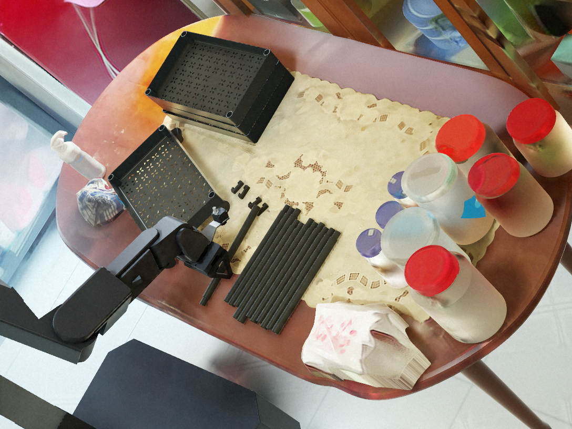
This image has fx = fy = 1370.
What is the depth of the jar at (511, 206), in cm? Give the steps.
Real size: about 10.5 cm
Edge pixels: (496, 220), (538, 183)
Size in pixels = sqrt((538 - 496)^2 + (220 - 183)^2) = 56 px
Distance = focal length * real size / size in pixels = 1370 * 10.5 / 56 = 256.9 cm
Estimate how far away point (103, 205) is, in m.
3.258
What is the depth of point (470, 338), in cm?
251.3
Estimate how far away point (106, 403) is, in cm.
363.1
